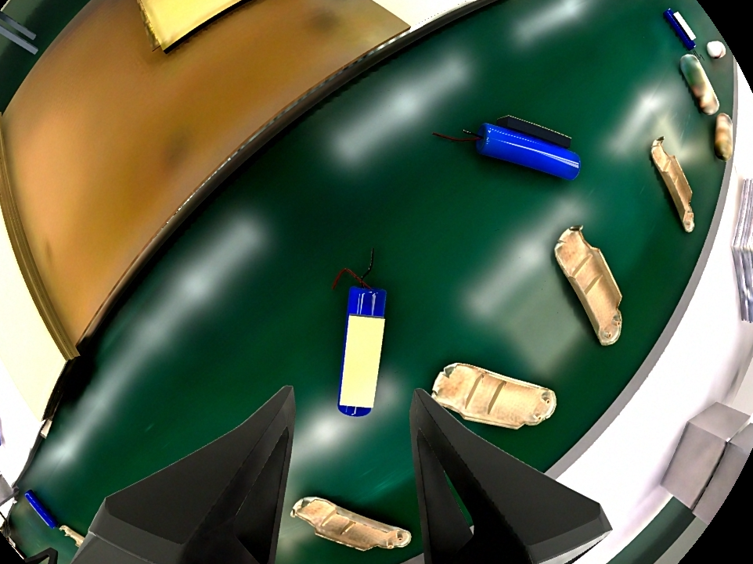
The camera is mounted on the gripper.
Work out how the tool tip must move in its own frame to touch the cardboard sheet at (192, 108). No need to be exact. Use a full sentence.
It's 9 cm left, 12 cm up and 8 cm forward in the gripper's frame.
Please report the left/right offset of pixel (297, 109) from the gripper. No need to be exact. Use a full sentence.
The horizontal offset in the image from the tool tip to pixel (297, 109) is 3 cm left.
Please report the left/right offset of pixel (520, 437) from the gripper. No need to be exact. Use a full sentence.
The horizontal offset in the image from the tool tip to pixel (520, 437) is 11 cm right.
